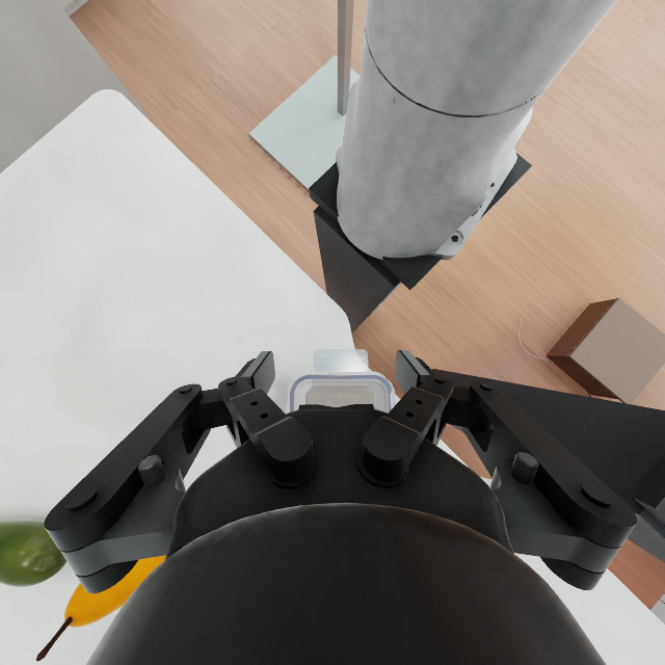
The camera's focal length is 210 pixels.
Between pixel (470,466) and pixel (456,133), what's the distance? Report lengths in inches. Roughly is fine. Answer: 45 inches
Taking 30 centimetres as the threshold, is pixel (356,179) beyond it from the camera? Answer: nope
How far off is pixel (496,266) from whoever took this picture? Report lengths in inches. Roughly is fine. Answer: 38 inches
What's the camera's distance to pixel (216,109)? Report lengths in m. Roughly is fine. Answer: 1.06 metres
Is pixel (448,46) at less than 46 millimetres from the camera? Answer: nope
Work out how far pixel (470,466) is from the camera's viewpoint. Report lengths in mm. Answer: 893 millimetres
